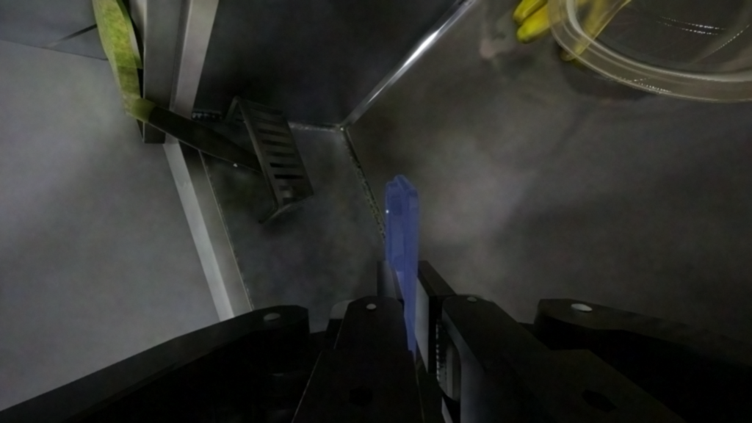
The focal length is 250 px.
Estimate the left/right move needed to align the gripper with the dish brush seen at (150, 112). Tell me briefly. Roughly 8.9 in left.
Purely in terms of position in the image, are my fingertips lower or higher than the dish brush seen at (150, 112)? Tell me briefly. The fingertips are lower in the image.
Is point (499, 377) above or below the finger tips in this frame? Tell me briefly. Point (499, 377) appears below the finger tips in the frame.
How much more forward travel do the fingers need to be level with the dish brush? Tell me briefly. The dish brush: 6.0 in.
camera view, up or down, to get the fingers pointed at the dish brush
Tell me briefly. Looks like up.
